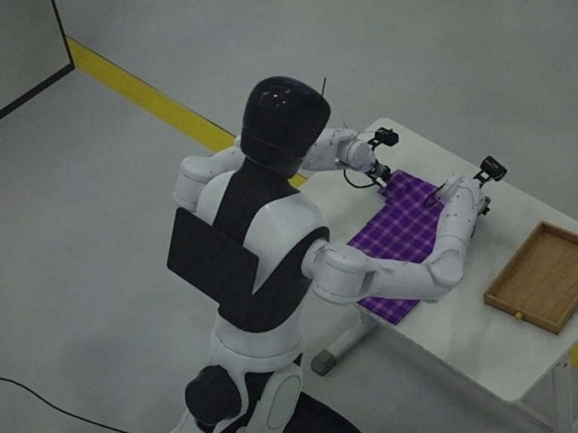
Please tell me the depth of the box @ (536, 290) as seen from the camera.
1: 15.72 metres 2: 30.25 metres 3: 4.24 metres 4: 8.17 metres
3
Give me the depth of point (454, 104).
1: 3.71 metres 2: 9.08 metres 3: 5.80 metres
3
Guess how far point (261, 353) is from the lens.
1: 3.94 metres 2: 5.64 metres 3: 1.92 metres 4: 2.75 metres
1
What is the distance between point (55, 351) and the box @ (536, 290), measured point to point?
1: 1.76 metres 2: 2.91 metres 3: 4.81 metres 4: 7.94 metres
1
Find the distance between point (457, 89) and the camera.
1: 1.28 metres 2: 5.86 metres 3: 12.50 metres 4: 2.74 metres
2
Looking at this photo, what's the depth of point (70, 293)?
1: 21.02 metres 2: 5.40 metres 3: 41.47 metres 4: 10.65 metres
2
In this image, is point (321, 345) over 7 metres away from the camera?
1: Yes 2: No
2
